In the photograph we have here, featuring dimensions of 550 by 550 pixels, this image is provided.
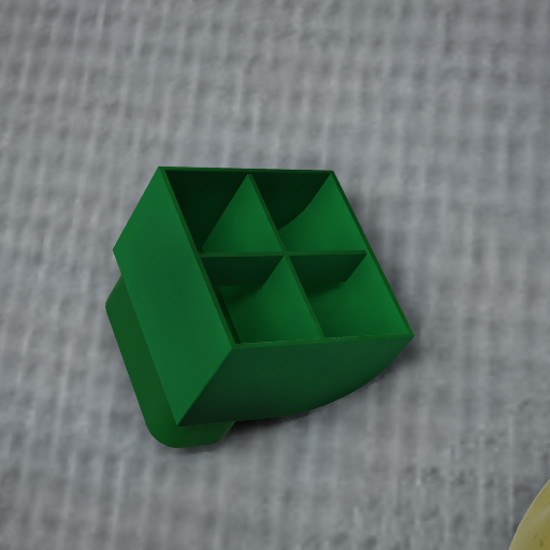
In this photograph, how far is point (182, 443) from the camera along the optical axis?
363 millimetres

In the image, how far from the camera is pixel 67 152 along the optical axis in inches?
17.14

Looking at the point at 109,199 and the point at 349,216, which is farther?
the point at 109,199

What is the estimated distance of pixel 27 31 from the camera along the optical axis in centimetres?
46.3

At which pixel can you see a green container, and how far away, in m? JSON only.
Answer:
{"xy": [259, 272], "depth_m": 0.356}

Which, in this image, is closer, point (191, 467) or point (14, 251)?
point (191, 467)

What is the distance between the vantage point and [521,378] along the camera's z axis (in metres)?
0.359

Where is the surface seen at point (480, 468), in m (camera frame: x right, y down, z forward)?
(0.055, 0.052, 0.352)

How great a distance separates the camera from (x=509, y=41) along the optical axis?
1.330 ft

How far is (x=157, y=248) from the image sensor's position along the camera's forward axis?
1.160 ft

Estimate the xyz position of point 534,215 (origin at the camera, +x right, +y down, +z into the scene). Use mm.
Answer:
(75, -17, 378)

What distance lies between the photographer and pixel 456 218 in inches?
15.15

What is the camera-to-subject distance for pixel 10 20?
1.533 feet

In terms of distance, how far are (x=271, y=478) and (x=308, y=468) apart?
11 millimetres

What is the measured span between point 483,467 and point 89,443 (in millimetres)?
116

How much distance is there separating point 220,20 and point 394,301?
13.3 centimetres

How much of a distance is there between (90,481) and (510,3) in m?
0.195

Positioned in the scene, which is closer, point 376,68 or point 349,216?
point 349,216
